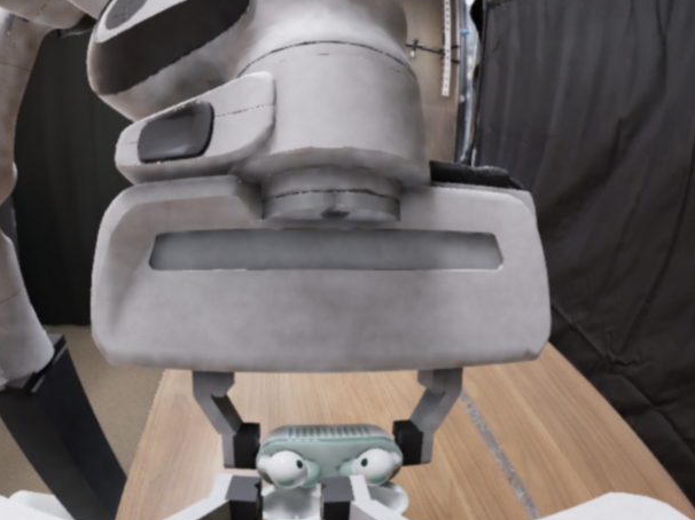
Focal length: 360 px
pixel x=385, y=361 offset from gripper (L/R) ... Right: 4 cm
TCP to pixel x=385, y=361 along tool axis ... 2 cm
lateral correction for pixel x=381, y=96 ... Right
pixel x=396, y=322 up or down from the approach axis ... Up
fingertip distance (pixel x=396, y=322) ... 7 cm
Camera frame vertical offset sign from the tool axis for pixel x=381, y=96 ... Up
